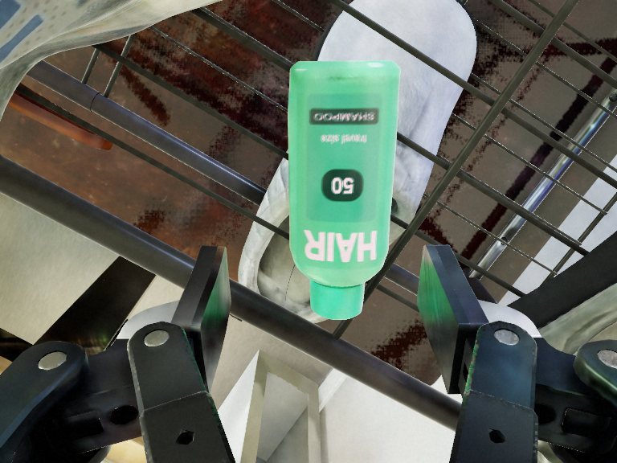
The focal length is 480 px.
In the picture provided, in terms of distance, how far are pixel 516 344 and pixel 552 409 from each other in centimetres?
1.4

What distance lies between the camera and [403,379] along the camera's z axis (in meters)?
0.22

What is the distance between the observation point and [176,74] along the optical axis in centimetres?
48.5

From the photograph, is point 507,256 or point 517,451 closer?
point 517,451

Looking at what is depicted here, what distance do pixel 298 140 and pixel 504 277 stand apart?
0.46 meters

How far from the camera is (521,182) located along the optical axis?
1.702 ft

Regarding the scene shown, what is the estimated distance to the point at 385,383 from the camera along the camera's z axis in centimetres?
22.1

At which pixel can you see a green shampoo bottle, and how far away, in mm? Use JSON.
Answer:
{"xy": [329, 186], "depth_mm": 173}

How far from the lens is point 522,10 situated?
1.524ft

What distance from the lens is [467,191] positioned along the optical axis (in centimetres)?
52.3

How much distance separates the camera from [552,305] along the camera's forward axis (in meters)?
0.19

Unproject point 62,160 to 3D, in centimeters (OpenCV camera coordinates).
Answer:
(-26.2, -7.6, 51.3)

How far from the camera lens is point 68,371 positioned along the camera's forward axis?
0.298ft

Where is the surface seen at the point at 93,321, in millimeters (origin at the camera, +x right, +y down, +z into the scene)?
(-400, 168, 898)

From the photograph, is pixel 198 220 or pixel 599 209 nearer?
pixel 599 209

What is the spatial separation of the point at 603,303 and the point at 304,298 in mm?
232

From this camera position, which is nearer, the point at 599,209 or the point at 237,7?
the point at 599,209

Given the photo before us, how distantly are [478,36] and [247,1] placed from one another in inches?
8.95

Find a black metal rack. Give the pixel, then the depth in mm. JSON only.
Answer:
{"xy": [566, 159], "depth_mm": 481}
